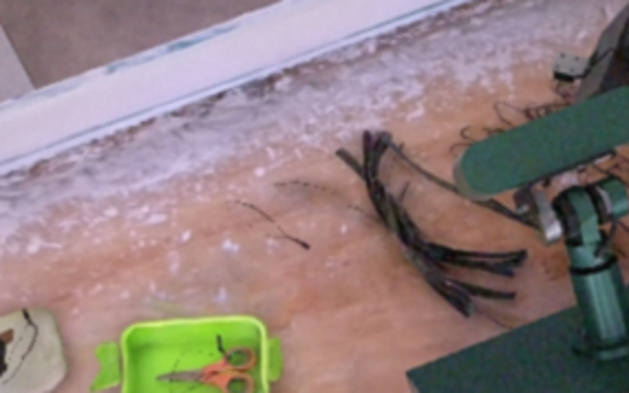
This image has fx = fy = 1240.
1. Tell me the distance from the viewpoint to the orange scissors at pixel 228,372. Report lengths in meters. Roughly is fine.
1.4
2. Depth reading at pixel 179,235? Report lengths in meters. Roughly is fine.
1.5
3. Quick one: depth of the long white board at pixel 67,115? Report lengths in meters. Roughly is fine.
1.6
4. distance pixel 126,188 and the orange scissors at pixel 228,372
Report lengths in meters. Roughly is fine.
0.3
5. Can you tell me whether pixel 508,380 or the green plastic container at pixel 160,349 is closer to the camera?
pixel 508,380
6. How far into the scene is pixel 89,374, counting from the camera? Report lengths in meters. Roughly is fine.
1.4
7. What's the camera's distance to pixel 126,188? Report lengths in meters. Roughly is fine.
1.6
